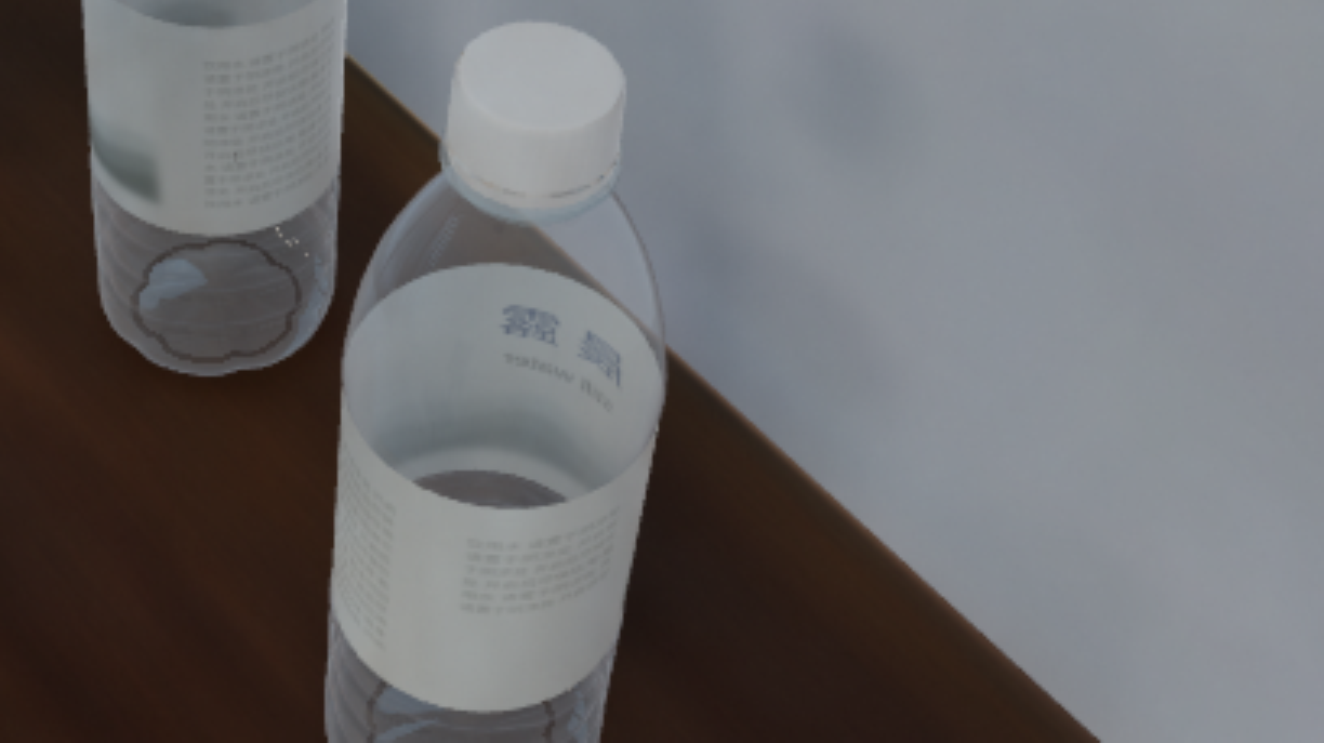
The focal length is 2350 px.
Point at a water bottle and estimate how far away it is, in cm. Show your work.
Position in the image: (537, 352)
Edges: (340, 434), (652, 449)
Span in the image = sqrt((652 - 340)^2 + (449 - 434)^2) = 312 px
Real span: about 6.1 cm
Distance from the camera = focal length * real span / span in the image = 2350 * 6.1 / 312 = 45.9 cm
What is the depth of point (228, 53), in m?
0.542
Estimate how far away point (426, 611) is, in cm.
46.8
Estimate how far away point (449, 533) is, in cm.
45.0
